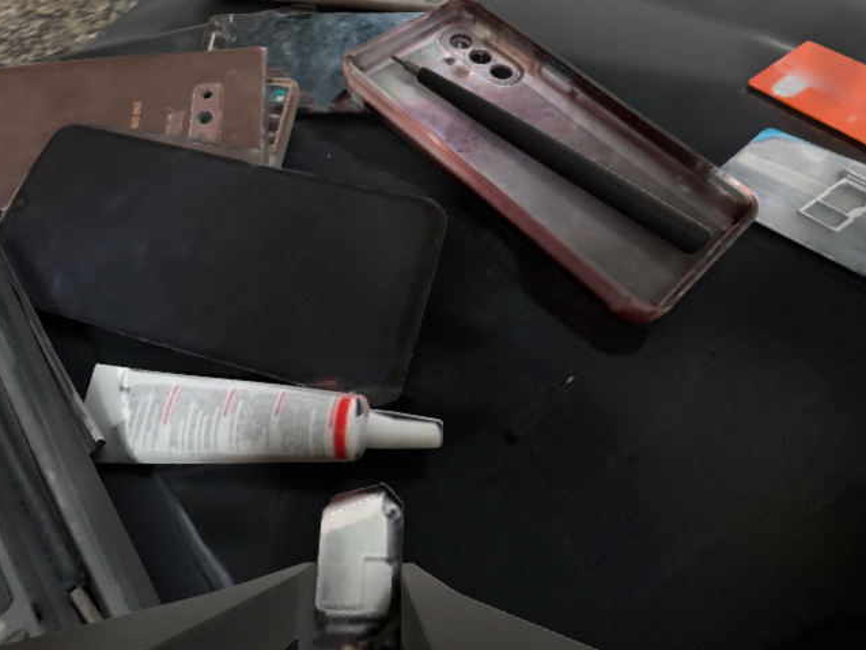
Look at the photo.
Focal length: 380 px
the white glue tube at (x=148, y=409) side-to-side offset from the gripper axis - 0.067 m left
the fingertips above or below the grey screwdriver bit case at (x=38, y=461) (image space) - below
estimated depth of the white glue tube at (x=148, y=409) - 0.114 m
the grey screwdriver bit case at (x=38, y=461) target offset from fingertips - 0.083 m left, 0.024 m up, 0.013 m forward
